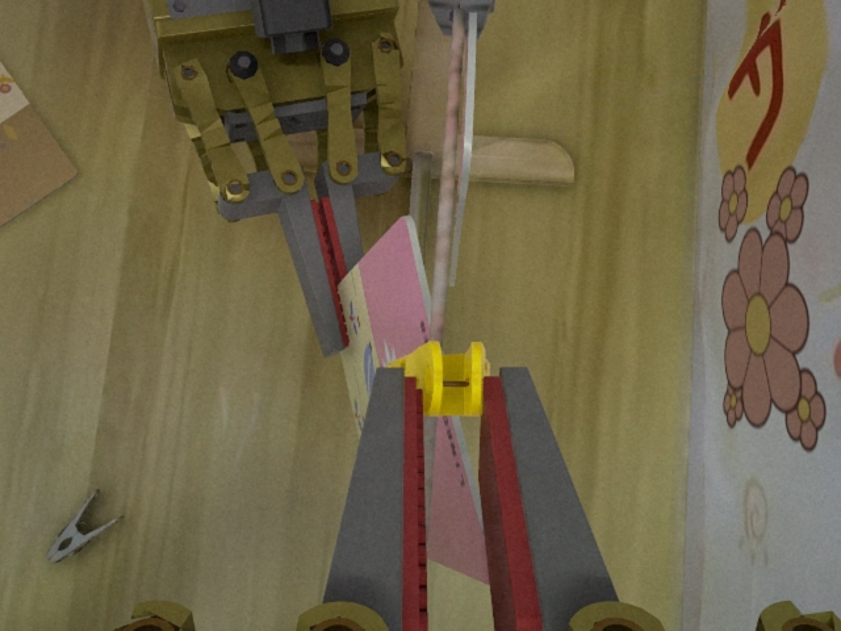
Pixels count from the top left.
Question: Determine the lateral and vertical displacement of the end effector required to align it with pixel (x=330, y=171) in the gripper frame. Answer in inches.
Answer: It's 1.4 inches to the left and 0.7 inches down.

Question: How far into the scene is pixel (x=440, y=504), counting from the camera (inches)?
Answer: I'd say 10.4 inches.

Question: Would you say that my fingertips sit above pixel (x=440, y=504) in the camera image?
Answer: Yes.

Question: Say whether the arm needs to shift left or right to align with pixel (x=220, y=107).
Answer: Confirmed: left.

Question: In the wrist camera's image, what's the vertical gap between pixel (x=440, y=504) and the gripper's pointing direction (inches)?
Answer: Shift 3.0 inches down to line up.

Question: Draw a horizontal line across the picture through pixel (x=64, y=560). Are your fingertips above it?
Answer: Yes.

